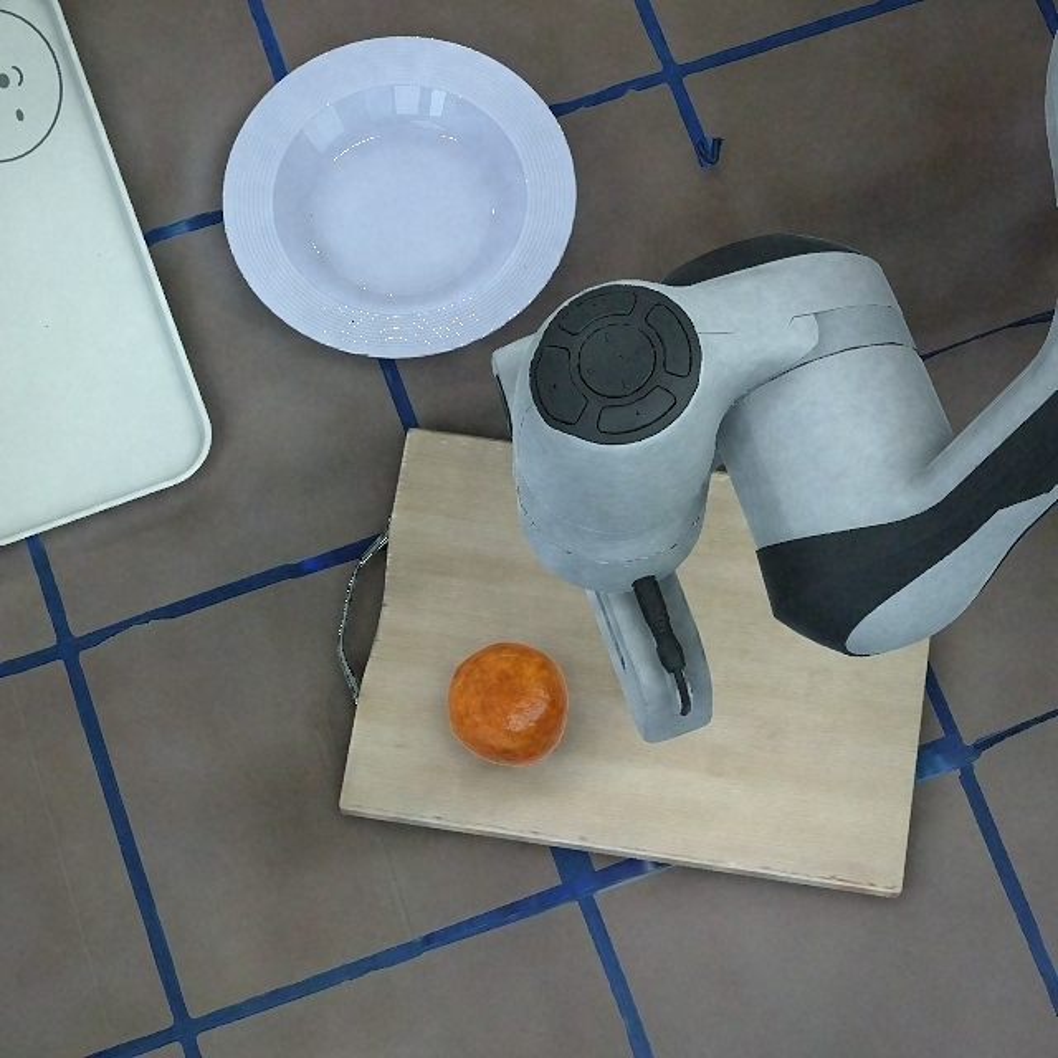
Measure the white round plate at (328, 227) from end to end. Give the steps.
Real span ≈ 22.0 cm
Endpoints: (223, 197), (576, 197)
Span in pixels = 576 − 223 = 353 px
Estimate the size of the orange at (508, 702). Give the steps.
Real span ≈ 7.1 cm
Endpoints: (508, 641), (508, 765)
Span in pixels = 765 − 641 = 124 px
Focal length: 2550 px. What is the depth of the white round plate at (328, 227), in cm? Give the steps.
Depth = focal length × real span ÷ span in pixels = 2550 × 22.0 ÷ 353 = 158.9 cm
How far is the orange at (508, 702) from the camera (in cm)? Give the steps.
Depth = focal length × real span ÷ span in pixels = 2550 × 7.1 ÷ 124 = 146.0 cm
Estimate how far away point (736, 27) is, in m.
1.662
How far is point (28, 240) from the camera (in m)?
1.617
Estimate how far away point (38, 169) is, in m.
1.633
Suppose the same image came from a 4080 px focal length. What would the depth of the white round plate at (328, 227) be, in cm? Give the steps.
Depth = focal length × real span ÷ span in pixels = 4080 × 22.0 ÷ 353 = 254.3 cm
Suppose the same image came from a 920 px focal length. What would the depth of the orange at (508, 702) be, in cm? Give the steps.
Depth = focal length × real span ÷ span in pixels = 920 × 7.1 ÷ 124 = 52.7 cm
